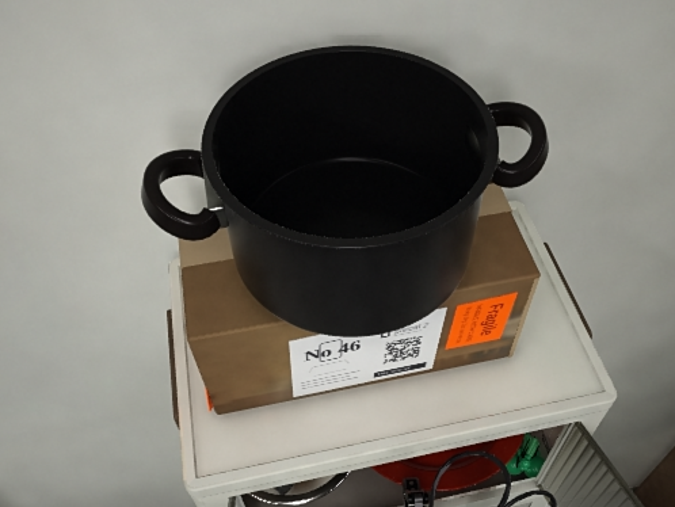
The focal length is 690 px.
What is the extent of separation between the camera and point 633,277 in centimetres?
115.6

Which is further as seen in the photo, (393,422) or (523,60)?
(523,60)

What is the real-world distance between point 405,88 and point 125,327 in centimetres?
58.3

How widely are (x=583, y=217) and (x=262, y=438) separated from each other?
1.907 feet

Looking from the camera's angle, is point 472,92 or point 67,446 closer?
point 472,92

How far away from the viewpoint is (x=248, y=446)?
709 millimetres

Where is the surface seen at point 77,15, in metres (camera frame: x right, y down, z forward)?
(-0.235, -0.215, 0.644)

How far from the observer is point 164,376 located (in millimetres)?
1137

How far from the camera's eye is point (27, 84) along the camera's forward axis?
0.69 metres

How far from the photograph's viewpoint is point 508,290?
0.66m

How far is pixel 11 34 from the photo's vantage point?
2.125 ft

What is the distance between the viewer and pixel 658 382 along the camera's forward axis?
1.52 meters

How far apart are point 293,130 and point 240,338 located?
214mm

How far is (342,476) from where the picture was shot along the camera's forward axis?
892 mm

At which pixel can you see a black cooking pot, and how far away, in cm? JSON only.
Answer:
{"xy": [340, 231], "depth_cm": 68.2}

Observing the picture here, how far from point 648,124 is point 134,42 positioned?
0.63 metres

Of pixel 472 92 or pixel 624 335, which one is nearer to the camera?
pixel 472 92

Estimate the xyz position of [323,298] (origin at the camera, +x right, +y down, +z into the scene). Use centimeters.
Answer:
(-1.1, 3.7, 55.7)
